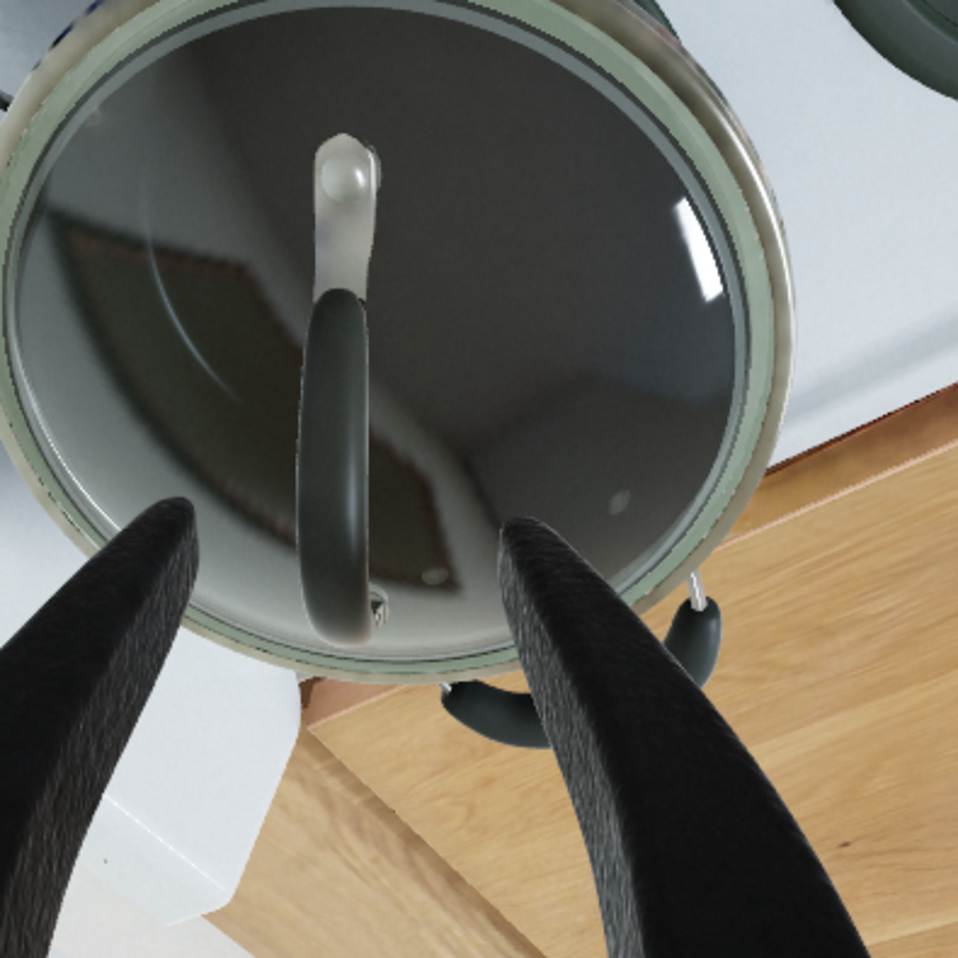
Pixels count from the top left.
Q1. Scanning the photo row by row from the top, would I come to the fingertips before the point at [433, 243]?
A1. no

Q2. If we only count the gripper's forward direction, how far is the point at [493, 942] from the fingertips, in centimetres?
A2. 18.9

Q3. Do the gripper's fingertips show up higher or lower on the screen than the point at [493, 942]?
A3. higher

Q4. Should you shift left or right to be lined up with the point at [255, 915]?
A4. left

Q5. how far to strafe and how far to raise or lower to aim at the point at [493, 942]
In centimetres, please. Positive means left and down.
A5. [-6.4, +38.4]

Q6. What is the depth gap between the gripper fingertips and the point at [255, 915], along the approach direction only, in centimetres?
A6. 20.1

